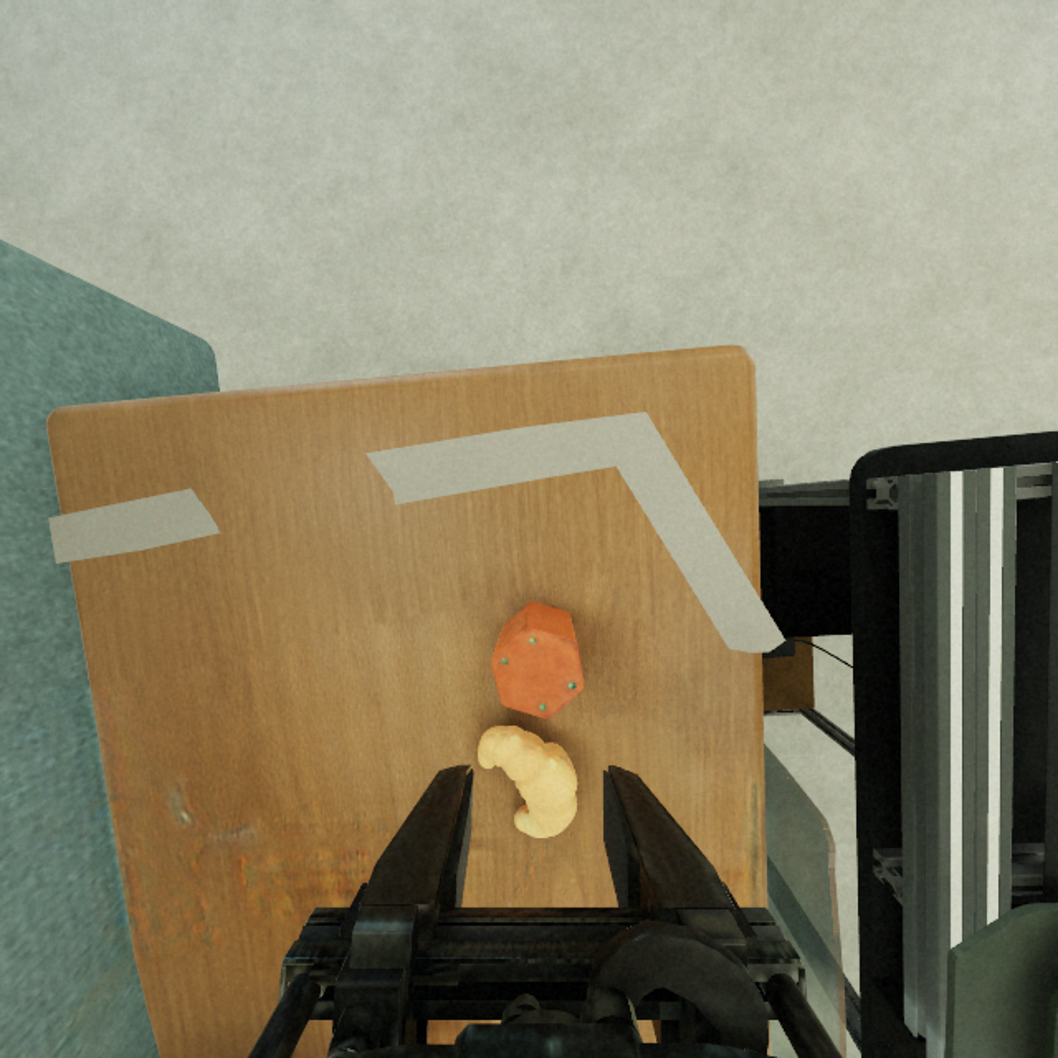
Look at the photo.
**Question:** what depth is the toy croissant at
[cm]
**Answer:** I'd say 16.2 cm.

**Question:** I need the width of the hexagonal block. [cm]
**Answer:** roughly 3.9 cm

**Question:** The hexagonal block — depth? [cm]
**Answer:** About 14.4 cm.

